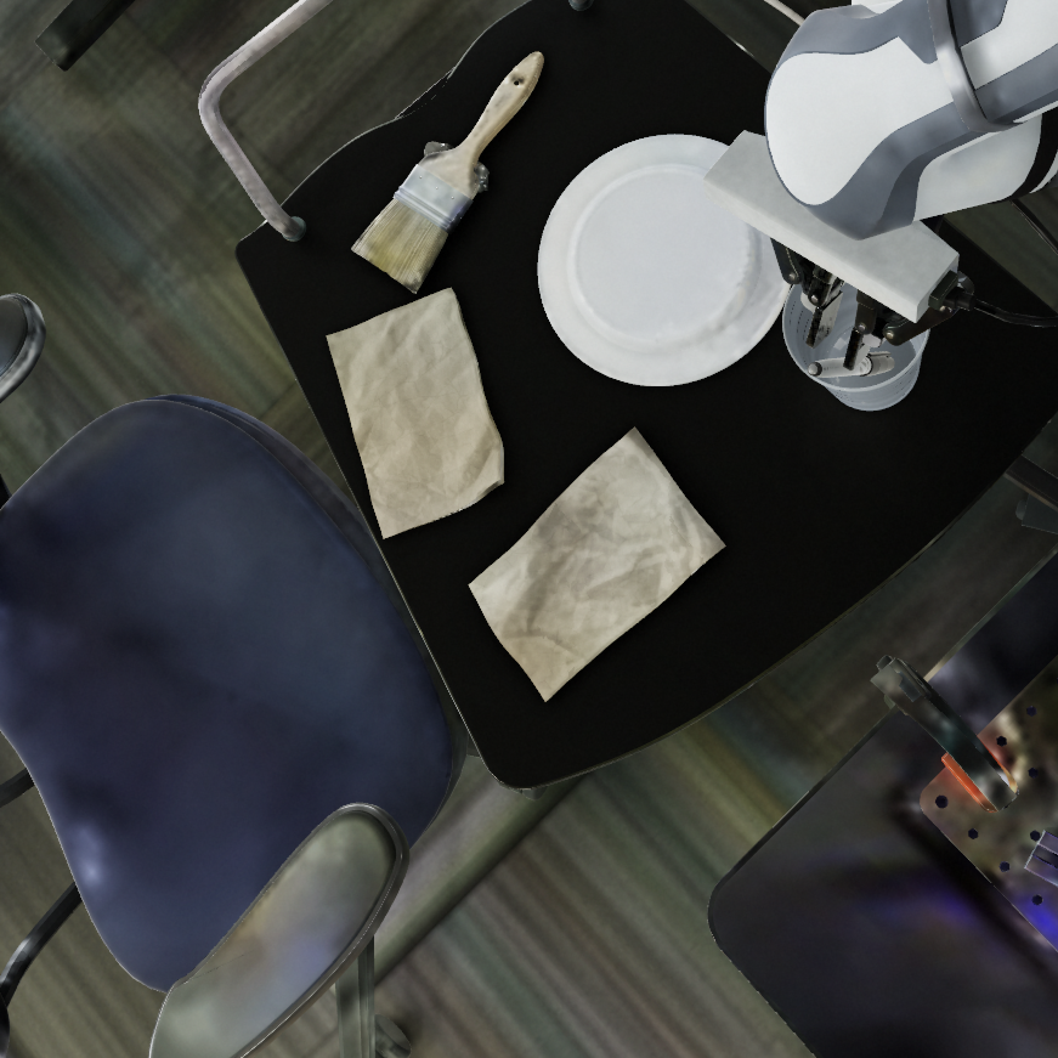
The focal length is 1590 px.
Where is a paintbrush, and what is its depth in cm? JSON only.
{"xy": [457, 176], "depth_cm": 119.4}
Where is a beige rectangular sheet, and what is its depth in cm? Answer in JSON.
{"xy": [623, 505], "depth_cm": 111.2}
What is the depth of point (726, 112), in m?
1.168
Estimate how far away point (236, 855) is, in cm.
135.3
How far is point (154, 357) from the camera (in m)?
2.036
